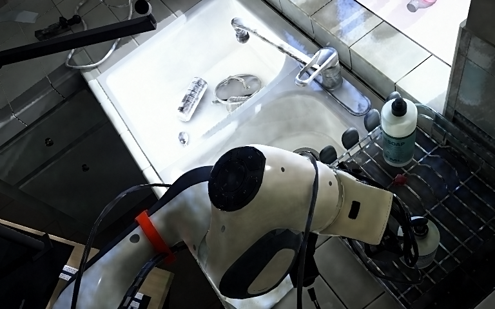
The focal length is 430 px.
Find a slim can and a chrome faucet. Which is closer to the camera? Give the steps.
Slim can: pixel (187, 109), depth: about 148.3 cm
Chrome faucet: pixel (354, 102), depth: about 107.1 cm
Comparison: 107.1 < 148.3
Closer to the camera: chrome faucet
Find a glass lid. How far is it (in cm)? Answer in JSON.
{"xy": [226, 90], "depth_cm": 146.9}
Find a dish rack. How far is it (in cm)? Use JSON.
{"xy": [461, 137], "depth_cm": 86.3}
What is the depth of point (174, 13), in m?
1.426
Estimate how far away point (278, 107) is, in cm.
119.6
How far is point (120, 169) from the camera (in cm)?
188.7
